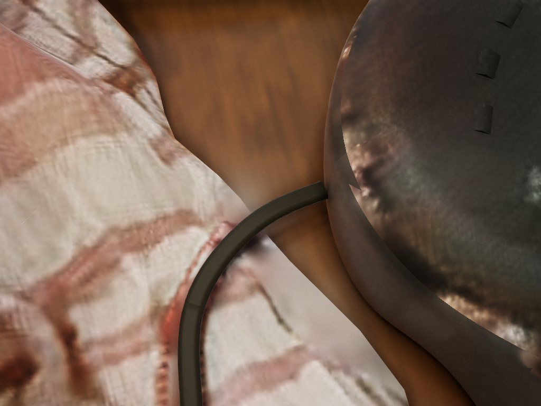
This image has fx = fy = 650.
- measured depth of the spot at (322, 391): 17.5 cm
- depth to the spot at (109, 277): 17.7 cm
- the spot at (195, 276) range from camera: 18.2 cm
